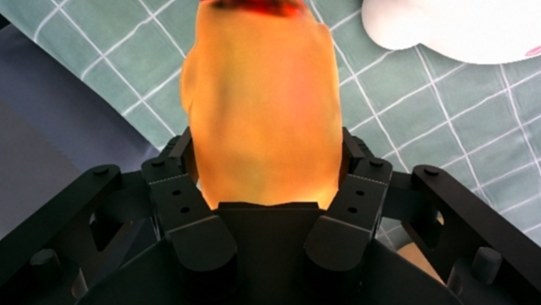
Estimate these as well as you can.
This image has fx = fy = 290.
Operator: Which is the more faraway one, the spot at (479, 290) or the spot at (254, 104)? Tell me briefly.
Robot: The spot at (254, 104) is farther.
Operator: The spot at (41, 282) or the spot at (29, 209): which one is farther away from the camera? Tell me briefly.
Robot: The more distant is the spot at (29, 209).
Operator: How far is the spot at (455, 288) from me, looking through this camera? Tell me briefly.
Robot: It's roughly 76 mm from the lens.
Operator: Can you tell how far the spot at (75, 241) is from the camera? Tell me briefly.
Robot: Maybe 84 mm.
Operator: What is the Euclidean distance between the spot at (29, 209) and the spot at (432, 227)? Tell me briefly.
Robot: approx 376 mm
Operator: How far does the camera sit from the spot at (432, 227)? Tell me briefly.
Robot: Roughly 109 mm from the viewpoint.
